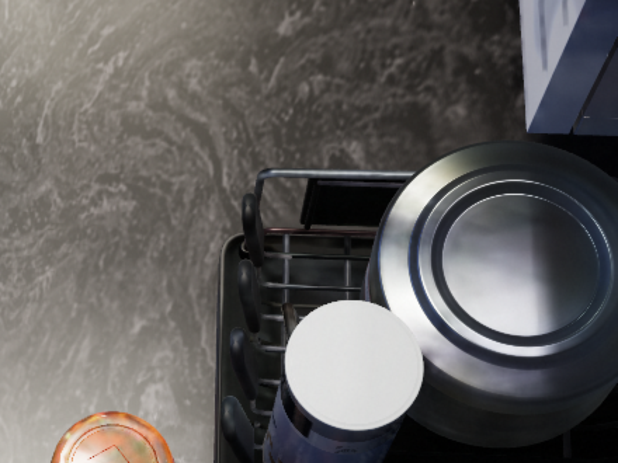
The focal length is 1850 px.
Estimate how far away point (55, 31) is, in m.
1.377
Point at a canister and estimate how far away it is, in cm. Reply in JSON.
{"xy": [363, 387], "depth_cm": 101.0}
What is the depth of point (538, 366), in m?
1.028
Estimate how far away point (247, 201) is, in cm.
113.7
